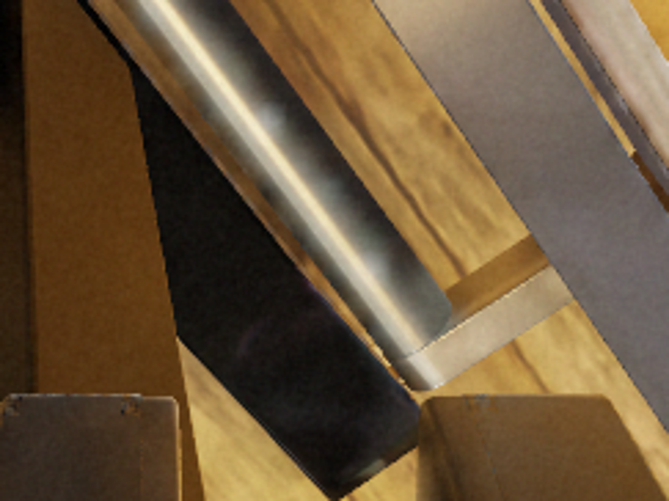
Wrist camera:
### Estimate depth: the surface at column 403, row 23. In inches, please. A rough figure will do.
around 11in

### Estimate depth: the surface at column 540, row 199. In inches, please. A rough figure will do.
around 11in

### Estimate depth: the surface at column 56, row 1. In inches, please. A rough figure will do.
around 31in

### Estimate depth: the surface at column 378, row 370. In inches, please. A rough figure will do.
around 38in

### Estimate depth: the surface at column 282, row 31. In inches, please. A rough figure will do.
around 40in

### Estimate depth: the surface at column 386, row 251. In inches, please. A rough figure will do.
around 13in

